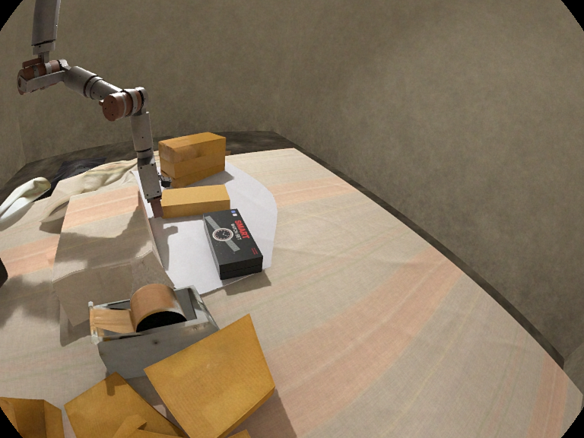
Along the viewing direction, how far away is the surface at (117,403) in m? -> 0.190
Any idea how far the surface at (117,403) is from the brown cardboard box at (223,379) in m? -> 0.167
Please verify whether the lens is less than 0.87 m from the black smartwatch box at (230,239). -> Yes
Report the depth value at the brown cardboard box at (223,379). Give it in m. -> 0.234
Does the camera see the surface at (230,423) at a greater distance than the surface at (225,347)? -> No
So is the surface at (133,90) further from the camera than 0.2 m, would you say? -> Yes
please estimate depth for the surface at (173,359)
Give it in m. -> 0.241
